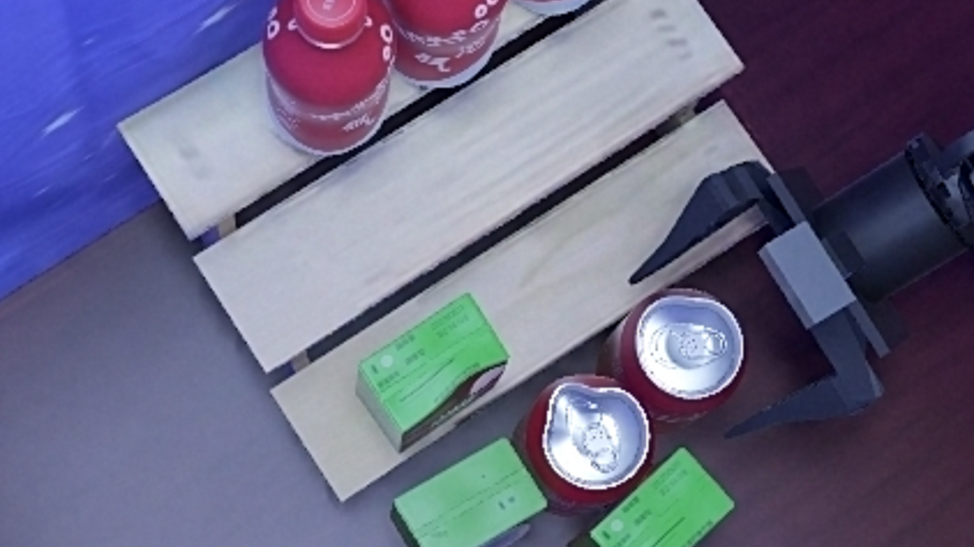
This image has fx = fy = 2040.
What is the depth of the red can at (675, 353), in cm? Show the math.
True span ≈ 6.5 cm
Opposite edges: (631, 311), (724, 401)
Apparent span = √((724 − 631)² + (401 − 311)²) = 129 px
Distance = focal length × true span / apparent span = 2040 × 6.5 / 129 = 102.8 cm
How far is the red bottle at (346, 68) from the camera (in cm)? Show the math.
True span ≈ 5.4 cm
Opposite edges: (266, 68), (391, 68)
Apparent span = 391 − 266 = 125 px
Distance = focal length × true span / apparent span = 2040 × 5.4 / 125 = 88.1 cm
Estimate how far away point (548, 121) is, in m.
1.06
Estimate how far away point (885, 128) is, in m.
1.18
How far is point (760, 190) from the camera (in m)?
1.05
